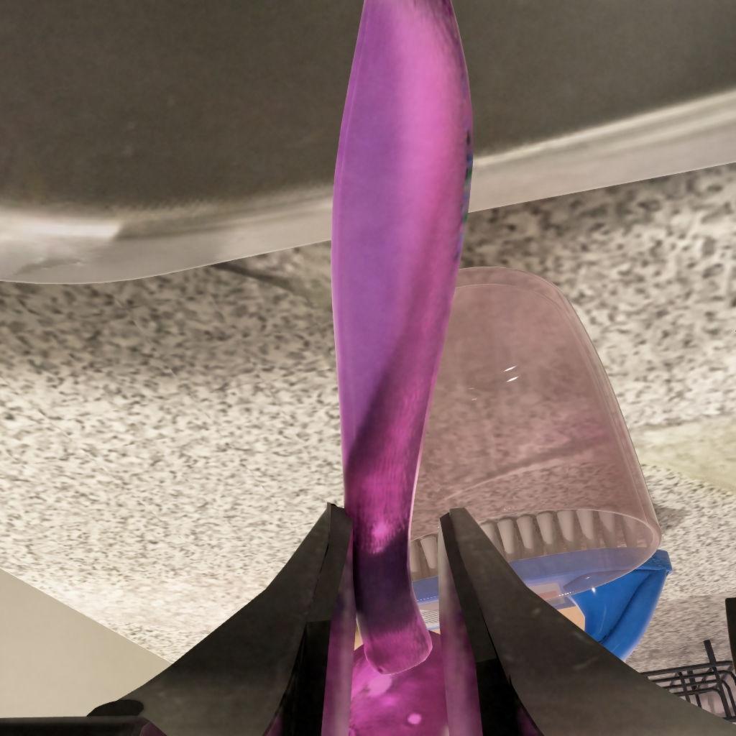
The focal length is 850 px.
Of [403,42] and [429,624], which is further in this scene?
[429,624]

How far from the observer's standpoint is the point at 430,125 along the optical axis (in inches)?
4.62

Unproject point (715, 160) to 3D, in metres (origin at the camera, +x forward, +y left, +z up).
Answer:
(0.257, -0.105, 0.062)

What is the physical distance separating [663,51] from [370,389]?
7.25 inches

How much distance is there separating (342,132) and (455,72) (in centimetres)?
1.7

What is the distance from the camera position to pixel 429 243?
0.407 ft

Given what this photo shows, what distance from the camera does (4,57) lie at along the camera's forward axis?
0.28 m

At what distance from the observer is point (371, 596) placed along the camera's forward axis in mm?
141

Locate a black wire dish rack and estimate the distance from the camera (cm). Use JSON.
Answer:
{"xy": [697, 691], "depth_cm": 88.0}

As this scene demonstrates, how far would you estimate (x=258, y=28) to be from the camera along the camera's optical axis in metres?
0.29

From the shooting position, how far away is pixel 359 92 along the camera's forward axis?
115 millimetres

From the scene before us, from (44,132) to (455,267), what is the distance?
190 mm

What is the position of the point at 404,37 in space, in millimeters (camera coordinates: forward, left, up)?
(112, -5, 43)

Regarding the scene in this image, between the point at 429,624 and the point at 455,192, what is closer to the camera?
the point at 455,192

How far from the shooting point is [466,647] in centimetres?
9.5

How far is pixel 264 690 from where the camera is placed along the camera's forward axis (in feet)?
0.26

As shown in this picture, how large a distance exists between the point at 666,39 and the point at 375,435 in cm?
19.0

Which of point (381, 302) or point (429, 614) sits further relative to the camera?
point (429, 614)
